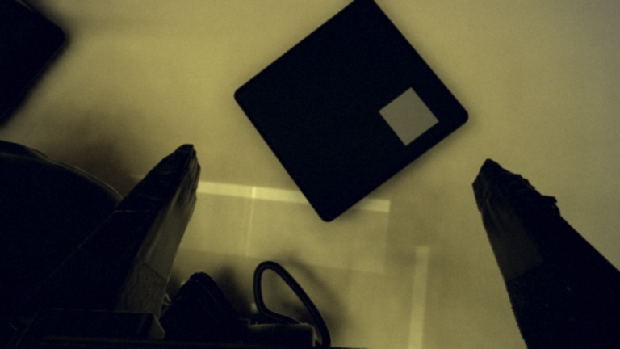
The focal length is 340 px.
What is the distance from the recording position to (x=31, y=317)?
0.064m

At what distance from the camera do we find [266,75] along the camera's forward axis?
7.66 inches

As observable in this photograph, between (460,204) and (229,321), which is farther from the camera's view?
(460,204)

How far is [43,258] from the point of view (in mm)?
128

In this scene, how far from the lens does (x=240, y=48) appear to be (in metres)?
0.215

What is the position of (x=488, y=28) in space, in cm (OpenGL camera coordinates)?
(10.6, 8.6, -19.9)

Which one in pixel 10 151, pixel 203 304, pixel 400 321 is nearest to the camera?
pixel 10 151

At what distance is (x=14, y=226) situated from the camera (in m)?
0.122

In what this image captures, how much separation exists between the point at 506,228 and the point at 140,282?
100mm

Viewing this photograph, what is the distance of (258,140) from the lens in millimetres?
208

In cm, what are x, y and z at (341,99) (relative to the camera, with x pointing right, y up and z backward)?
(1.8, 4.2, -18.9)

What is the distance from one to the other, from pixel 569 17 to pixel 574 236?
17.3cm

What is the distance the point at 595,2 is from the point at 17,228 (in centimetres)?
30.5

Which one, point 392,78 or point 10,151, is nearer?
point 10,151

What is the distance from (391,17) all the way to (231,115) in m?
0.116

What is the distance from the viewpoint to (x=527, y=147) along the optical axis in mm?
191

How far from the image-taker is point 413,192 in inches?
7.71

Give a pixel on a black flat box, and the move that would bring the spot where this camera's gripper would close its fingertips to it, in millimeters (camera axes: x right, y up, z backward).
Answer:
(358, 119), offset (17, 24, -62)
